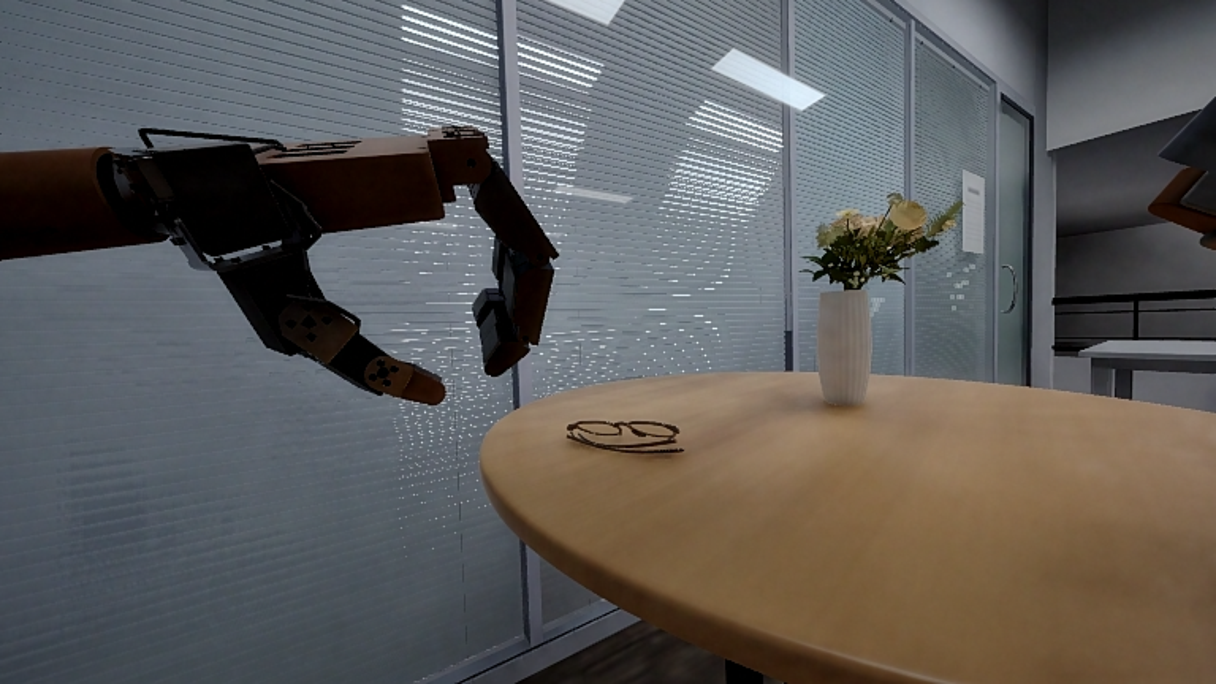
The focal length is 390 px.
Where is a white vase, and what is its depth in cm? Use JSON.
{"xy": [844, 353], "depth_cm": 62.8}
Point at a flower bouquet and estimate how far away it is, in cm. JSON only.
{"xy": [903, 235], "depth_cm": 56.3}
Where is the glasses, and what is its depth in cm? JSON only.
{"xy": [585, 426], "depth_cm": 49.7}
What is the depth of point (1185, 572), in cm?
21.5
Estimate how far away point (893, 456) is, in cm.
40.5
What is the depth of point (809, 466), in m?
0.387
